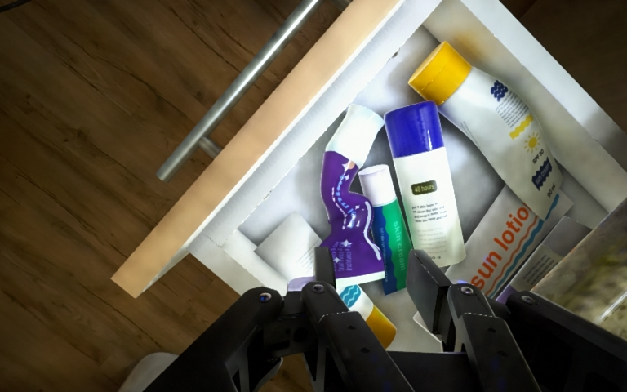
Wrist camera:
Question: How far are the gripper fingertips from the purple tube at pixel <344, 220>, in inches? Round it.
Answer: 3

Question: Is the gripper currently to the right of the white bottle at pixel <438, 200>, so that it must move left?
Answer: No.

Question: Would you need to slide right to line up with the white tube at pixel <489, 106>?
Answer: Yes.

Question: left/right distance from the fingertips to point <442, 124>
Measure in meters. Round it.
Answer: right by 0.08

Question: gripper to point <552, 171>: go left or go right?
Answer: right

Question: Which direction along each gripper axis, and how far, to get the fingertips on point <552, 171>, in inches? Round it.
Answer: right by 6, up by 1 and forward by 4

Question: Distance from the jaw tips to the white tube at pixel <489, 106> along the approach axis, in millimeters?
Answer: 87

